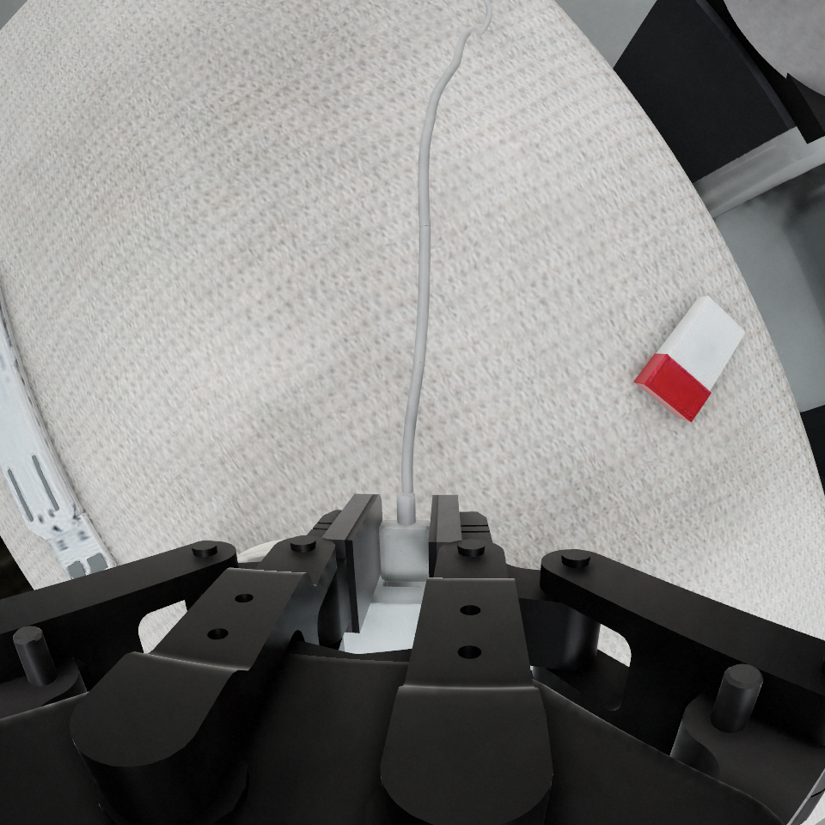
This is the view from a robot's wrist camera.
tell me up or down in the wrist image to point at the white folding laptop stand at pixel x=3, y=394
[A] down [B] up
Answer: [B] up
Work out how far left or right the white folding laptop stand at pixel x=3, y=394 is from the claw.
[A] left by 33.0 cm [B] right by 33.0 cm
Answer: [A] left by 33.0 cm
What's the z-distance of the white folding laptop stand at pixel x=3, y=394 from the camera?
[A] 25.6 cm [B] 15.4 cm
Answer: [A] 25.6 cm
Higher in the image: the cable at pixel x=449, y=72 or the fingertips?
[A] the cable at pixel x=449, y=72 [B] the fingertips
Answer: [A] the cable at pixel x=449, y=72
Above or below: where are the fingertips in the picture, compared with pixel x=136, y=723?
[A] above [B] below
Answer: [A] above
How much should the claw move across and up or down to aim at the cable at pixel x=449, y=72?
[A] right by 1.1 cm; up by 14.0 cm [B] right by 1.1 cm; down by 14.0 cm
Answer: [A] right by 1.1 cm; up by 14.0 cm
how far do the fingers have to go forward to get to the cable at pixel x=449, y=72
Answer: 2.2 cm
